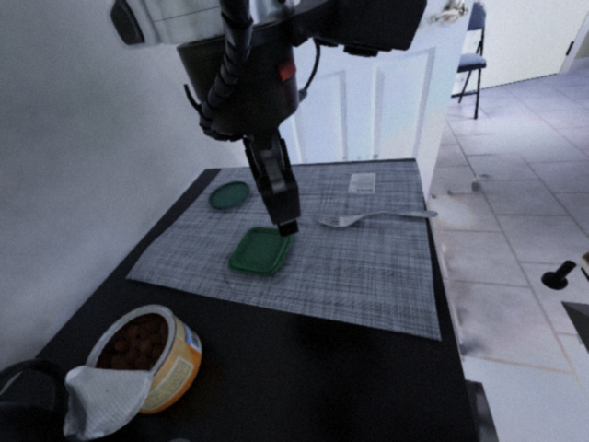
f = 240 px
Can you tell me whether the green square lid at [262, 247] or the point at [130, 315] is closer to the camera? The point at [130, 315].
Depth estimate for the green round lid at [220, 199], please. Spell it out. Four hundred ninety millimetres.
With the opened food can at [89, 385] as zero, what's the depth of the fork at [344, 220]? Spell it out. One hundred seventy-seven millimetres.
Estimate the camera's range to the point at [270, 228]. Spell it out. Three hundred eighty-seven millimetres.
